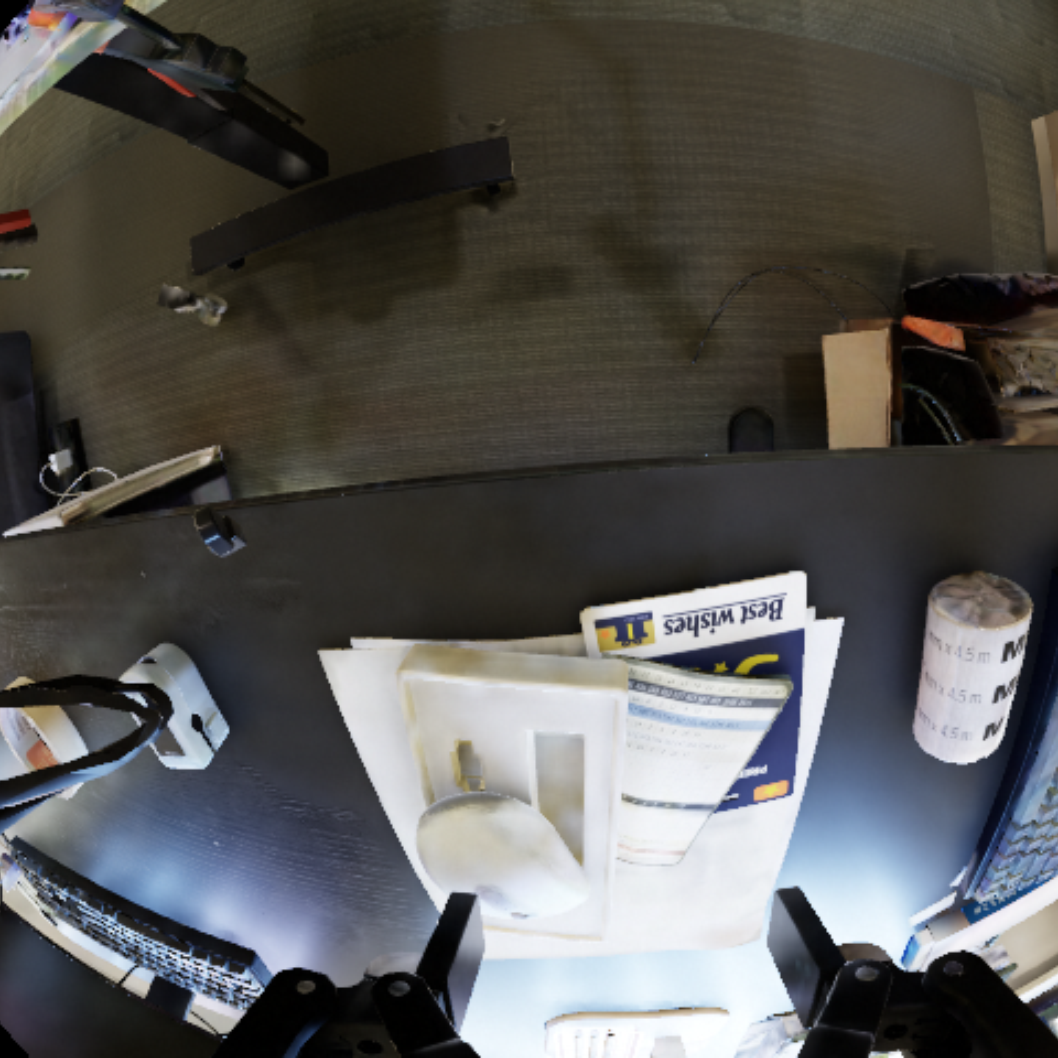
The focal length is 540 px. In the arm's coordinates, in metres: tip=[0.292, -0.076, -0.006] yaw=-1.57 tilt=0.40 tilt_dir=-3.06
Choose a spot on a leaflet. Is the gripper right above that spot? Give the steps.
Leaflet: at (713, 622)
Where the gripper would land: (611, 733)
Gap right in the picture ≈ 0.042 m
Gap up in the picture ≈ 0.037 m
Picture right, in the arm's axes = (cos(yaw), sin(yaw)) = (cos(-1.57), sin(-1.57)) = (0.001, -1.000)
Picture up, in the arm's axes = (-sin(yaw), cos(yaw)) = (1.000, 0.001)
Move = gap right × picture right + gap up × picture up = 0.042 × (0.001, -1.000) + 0.037 × (1.000, 0.001) = (0.037, -0.042) m
Goal = tip + move = (0.292, -0.076) + (0.037, -0.042) = (0.329, -0.118) m
Length of the move = √(0.037² + (-0.042)²) = 0.056 m
Lined up (within 0.02 m)? 0.056 ≥ 0.02, so no
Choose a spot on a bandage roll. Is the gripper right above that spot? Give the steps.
Bandage roll: at (984, 660)
Where the gripper would land: (611, 733)
Gap right in the picture ≈ 0.151 m
Gap up in the picture ≈ 0.033 m
Picture right, in the arm's axes = (cos(yaw), sin(yaw)) = (cos(-1.57), sin(-1.57)) = (0.001, -1.000)
Picture up, in the arm's axes = (-sin(yaw), cos(yaw)) = (1.000, 0.001)
Move = gap right × picture right + gap up × picture up = 0.151 × (0.001, -1.000) + 0.033 × (1.000, 0.001) = (0.033, -0.151) m
Goal = tip + move = (0.292, -0.076) + (0.033, -0.151) = (0.325, -0.227) m
Length of the move = √(0.033² + (-0.151)²) = 0.155 m
Lined up (within 0.02 m)? 0.155 ≥ 0.02, so no
